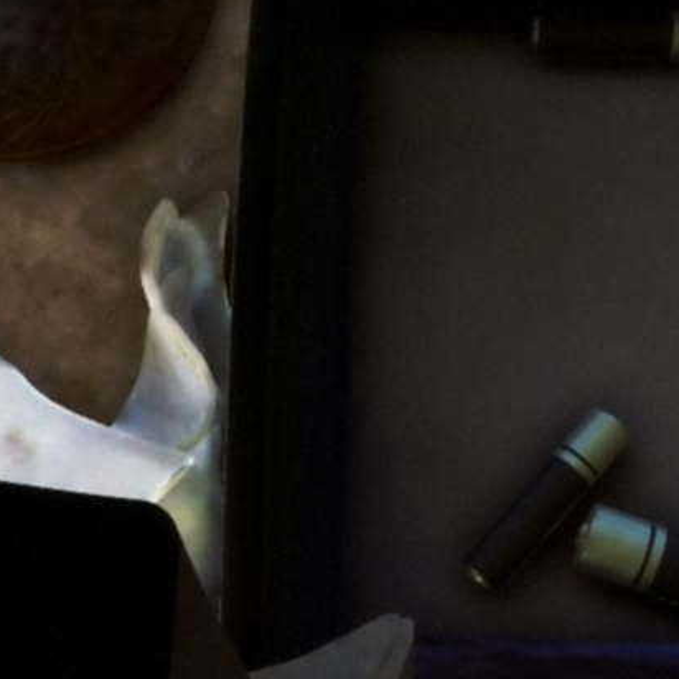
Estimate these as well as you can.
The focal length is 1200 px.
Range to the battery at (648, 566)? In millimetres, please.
235
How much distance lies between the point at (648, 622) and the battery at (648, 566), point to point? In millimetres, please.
18
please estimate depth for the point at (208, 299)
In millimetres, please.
262
